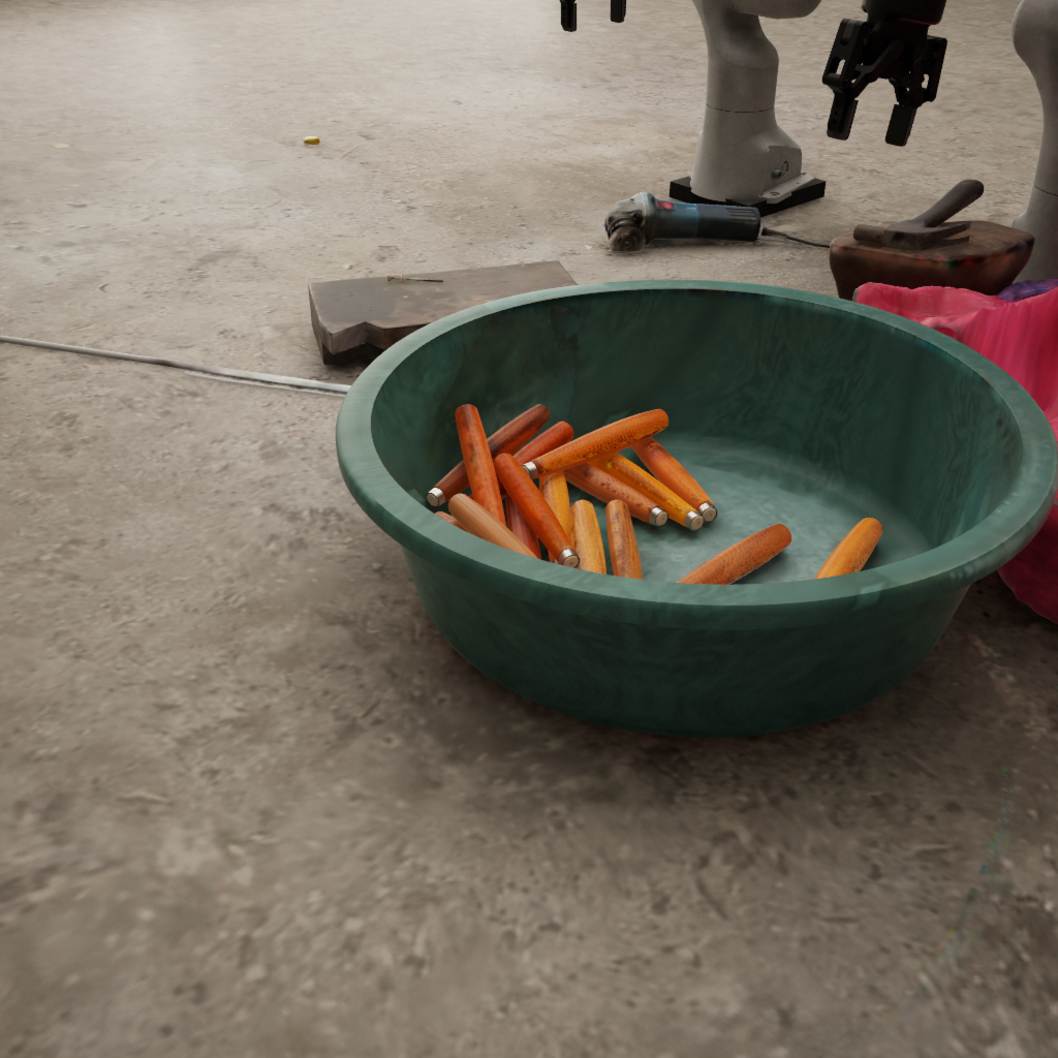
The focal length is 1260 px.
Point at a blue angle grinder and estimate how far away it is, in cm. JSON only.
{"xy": [661, 222], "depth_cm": 191.6}
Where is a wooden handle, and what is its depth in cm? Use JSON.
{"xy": [852, 545], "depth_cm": 116.0}
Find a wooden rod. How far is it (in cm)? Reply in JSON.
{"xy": [530, 421], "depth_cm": 129.6}
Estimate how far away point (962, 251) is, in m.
1.473
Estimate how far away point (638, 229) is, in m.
1.896
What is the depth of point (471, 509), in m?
1.148
